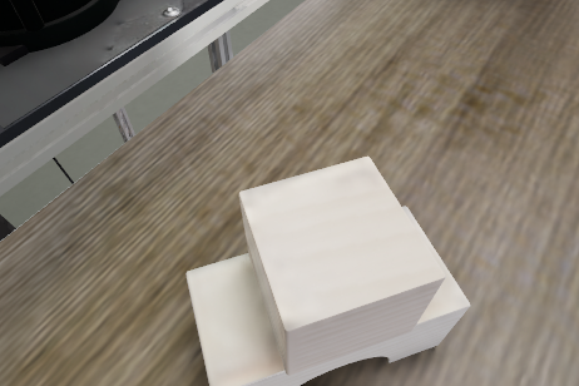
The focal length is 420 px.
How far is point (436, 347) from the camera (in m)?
0.12
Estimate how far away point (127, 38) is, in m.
0.21
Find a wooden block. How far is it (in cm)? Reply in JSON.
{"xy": [328, 265], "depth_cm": 7.5}
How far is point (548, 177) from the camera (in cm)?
15.7
